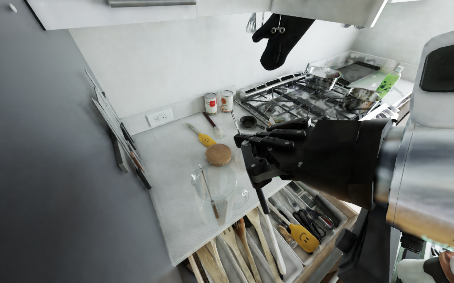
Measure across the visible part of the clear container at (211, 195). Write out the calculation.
Physical span ≈ 13.1 cm
Edges: (197, 205), (236, 178)
Span in pixels = √((236 − 197)² + (205 − 178)²) = 47 px
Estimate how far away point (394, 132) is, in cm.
10.8
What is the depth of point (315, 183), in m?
0.140
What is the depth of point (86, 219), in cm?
16.1
